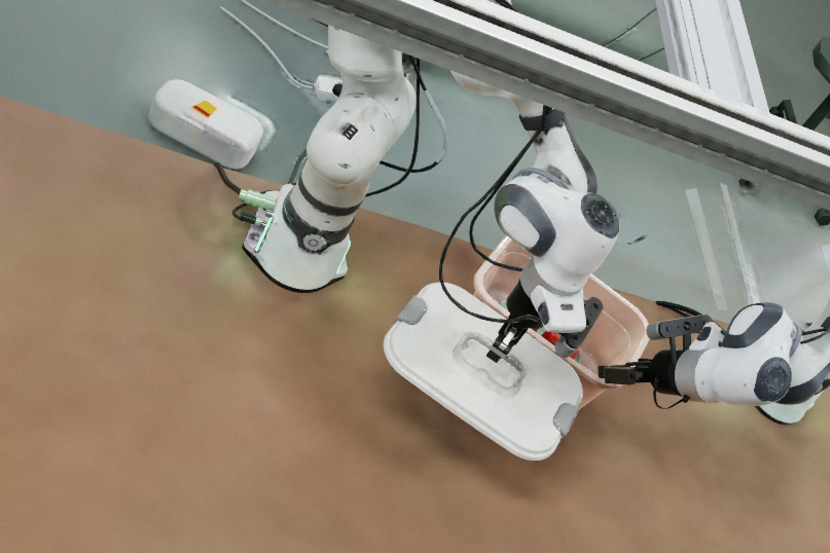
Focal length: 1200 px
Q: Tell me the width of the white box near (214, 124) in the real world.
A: ~16 cm.
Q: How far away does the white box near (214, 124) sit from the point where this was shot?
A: ~317 cm.
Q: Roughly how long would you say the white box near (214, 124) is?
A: ~29 cm.
